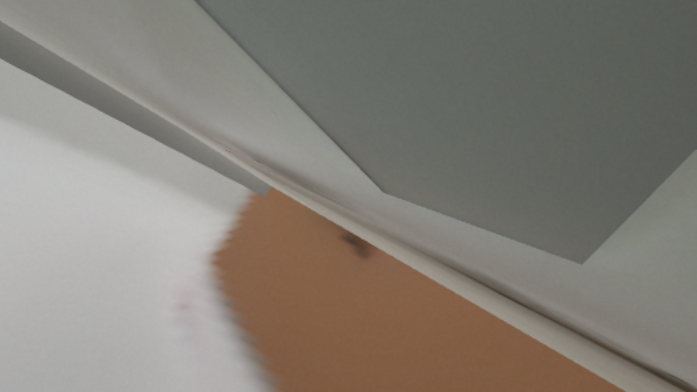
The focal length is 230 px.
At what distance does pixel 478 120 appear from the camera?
4.1cm

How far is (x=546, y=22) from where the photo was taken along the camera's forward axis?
0.92 inches

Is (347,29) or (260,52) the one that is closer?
(347,29)

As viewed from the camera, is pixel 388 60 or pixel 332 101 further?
pixel 332 101

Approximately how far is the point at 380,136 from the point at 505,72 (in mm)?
39

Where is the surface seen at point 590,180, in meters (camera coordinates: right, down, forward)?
(0.041, -0.003, 0.040)

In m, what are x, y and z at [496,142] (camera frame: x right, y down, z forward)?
(0.028, -0.010, 0.043)

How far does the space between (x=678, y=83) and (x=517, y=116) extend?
0.01m

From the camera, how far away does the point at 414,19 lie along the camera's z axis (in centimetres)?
3.0

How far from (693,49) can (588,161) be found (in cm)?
2.0

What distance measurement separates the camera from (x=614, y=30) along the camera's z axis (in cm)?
2.1

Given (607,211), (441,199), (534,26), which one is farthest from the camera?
(441,199)

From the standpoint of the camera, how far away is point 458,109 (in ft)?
0.13

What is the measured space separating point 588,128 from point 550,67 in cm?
1.2

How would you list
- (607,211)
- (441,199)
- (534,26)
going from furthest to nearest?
1. (441,199)
2. (607,211)
3. (534,26)

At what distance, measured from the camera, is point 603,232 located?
0.169 ft

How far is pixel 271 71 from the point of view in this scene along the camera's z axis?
0.07m

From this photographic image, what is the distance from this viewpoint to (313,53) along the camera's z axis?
0.05 m

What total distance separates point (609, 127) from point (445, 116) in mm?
22

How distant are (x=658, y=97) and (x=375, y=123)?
1.81 inches

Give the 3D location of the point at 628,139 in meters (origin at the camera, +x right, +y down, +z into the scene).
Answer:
(0.036, -0.007, 0.030)

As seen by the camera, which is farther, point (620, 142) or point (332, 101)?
point (332, 101)

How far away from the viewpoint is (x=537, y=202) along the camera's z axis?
0.06m
